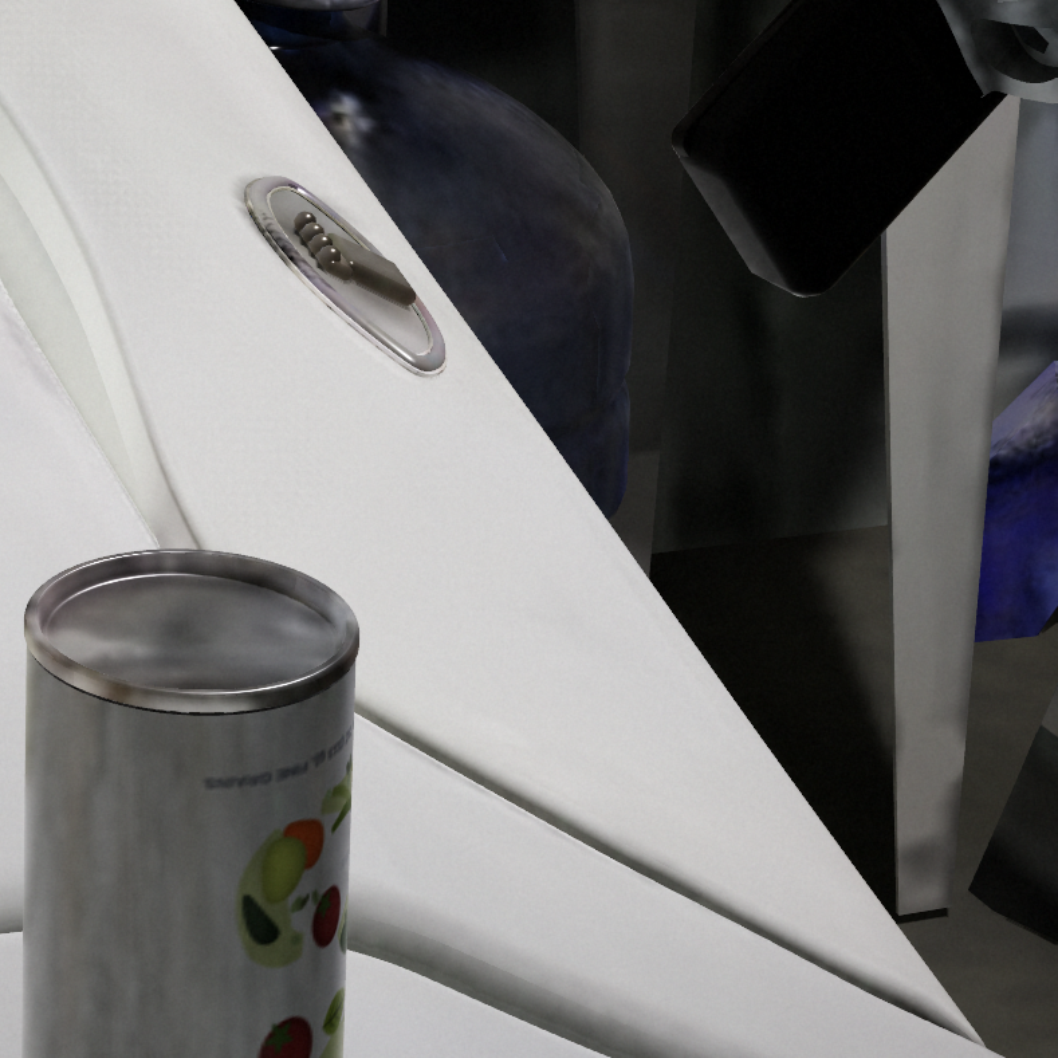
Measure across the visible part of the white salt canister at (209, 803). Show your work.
Actual size ≈ 4.0 cm
Opposite edges: (24, 802), (350, 804)
Size in the image = √((350 − 24)² + (804 − 802)²) = 326 px
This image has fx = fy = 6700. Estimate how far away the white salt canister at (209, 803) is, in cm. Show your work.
Depth = focal length × actual size ÷ size in the image = 6700 × 4.0 ÷ 326 = 82.2 cm
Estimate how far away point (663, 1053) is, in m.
0.978
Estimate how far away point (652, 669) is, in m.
1.155
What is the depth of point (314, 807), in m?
0.804
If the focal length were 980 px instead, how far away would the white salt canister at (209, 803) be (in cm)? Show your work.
Depth = focal length × actual size ÷ size in the image = 980 × 4.0 ÷ 326 = 12.0 cm
